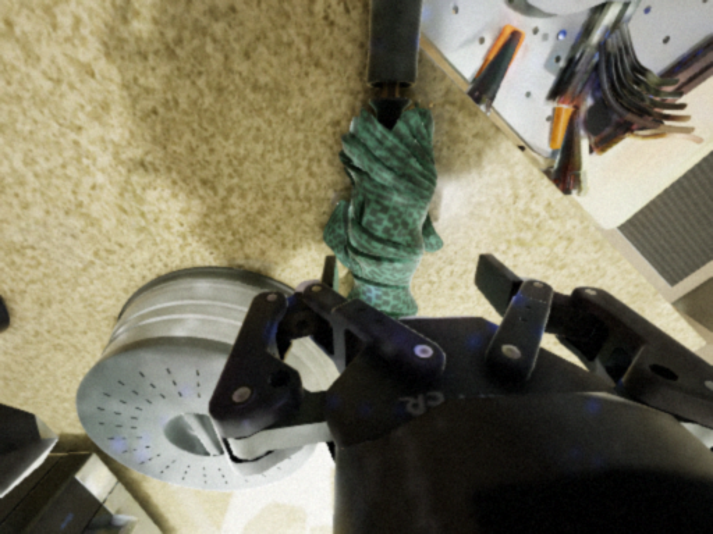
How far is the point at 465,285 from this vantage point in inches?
10.53

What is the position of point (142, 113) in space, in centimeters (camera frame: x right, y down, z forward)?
(-16.1, -11.6, 19.6)

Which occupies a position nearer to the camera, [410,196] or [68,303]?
[410,196]

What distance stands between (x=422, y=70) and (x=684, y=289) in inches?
77.06

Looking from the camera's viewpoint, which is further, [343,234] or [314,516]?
[314,516]

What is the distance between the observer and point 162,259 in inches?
9.84

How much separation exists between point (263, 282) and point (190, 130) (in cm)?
13.8

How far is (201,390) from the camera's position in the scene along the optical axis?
21.0cm

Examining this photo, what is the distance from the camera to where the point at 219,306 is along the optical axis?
0.226 meters

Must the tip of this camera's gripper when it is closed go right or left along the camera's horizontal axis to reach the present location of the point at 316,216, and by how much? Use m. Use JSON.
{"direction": "left", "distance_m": 0.067}

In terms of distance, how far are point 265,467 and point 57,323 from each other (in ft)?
1.193

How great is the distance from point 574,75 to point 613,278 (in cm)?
21.6

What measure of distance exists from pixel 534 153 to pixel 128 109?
42.6 cm

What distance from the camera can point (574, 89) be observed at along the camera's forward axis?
27.7 centimetres

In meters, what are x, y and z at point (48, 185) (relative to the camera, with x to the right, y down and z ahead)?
(-0.259, -0.068, 0.218)

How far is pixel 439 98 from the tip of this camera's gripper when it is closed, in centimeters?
12.7

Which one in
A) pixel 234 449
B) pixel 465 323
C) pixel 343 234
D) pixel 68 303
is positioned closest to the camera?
pixel 234 449

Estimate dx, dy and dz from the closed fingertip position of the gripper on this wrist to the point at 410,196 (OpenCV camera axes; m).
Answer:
(0.004, -0.042, 0.000)

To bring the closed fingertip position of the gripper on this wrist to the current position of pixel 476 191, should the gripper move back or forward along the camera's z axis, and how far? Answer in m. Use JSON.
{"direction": "forward", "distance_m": 0.052}

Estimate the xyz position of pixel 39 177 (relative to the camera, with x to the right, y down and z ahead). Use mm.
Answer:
(-263, -74, 215)

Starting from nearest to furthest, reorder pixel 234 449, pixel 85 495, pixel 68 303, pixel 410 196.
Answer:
pixel 234 449
pixel 410 196
pixel 68 303
pixel 85 495

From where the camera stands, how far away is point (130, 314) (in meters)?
0.236

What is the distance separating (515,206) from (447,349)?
202 millimetres

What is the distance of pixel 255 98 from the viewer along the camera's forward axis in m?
0.193

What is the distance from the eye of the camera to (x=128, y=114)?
0.196 m

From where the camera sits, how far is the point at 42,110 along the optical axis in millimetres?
194

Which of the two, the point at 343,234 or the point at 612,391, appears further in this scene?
the point at 343,234
